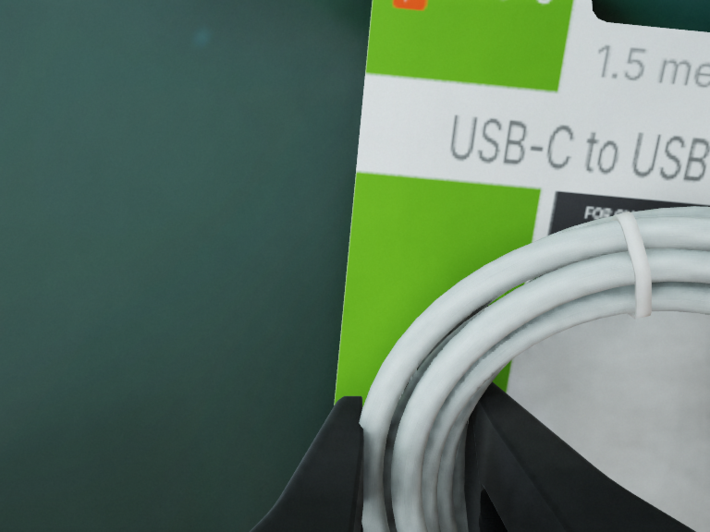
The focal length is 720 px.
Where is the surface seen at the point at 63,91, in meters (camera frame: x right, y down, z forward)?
(-0.048, -0.029, 0.119)

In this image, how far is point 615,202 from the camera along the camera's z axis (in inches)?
4.82

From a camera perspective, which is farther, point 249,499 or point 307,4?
point 249,499

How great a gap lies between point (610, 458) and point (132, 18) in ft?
0.377

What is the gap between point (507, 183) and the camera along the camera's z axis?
0.121 m

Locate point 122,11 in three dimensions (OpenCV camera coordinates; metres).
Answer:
(-0.037, -0.040, 0.115)

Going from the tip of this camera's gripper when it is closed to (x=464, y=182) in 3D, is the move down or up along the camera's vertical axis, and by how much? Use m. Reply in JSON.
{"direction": "up", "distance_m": 0.036}

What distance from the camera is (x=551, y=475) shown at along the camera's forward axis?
0.066 metres

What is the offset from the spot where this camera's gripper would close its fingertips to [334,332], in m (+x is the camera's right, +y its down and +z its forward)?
(-0.012, -0.010, 0.029)

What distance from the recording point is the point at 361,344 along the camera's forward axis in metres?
0.130

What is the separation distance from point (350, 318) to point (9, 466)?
2.87 inches

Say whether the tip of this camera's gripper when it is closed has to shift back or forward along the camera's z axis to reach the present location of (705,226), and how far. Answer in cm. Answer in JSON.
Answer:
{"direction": "back", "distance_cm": 2.7}

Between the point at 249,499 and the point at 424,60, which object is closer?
the point at 424,60

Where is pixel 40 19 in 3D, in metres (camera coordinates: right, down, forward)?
(-0.050, -0.039, 0.115)

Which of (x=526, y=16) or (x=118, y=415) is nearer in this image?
(x=526, y=16)

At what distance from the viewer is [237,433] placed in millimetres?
137

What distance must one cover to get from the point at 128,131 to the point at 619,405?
3.93 inches

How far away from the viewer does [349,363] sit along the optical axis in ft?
0.431

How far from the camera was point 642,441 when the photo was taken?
0.136 metres

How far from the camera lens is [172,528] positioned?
14.4 cm

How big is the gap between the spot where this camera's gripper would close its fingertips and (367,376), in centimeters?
3.0

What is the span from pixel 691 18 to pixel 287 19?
0.210 ft

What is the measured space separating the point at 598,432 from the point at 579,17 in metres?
0.074

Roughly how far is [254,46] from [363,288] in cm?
4.4

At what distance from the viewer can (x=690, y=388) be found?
0.133m
